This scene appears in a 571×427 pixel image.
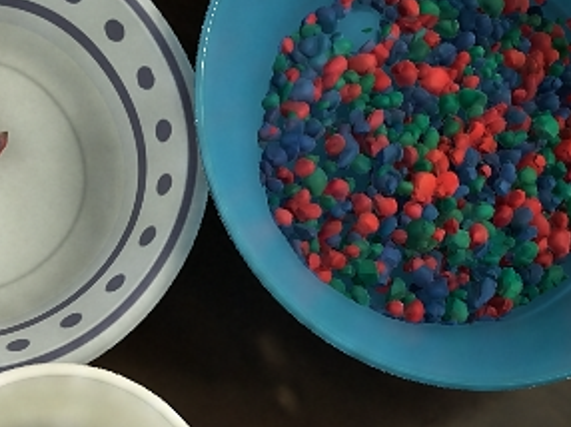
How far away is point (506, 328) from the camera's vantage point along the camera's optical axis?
680 mm

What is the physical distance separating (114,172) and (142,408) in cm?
13.4

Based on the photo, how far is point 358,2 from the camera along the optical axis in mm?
710

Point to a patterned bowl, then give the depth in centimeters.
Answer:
(44, 266), 68.0 centimeters

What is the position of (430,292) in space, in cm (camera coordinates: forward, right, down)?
(68.6, 4.7, 2.6)

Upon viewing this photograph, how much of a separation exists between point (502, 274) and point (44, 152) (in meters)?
0.155

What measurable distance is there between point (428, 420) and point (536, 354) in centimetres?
5.7

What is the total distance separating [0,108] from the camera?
0.687m

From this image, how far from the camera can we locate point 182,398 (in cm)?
68.2

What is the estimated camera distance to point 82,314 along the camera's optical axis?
0.649 m

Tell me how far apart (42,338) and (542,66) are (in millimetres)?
193

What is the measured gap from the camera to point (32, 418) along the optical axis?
621mm

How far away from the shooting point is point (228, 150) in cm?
65.5

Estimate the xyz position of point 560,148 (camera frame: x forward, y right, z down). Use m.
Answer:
(0.703, 0.091, -0.021)

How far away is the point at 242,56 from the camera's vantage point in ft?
2.197

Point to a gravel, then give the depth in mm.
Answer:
[446,148], 696 mm
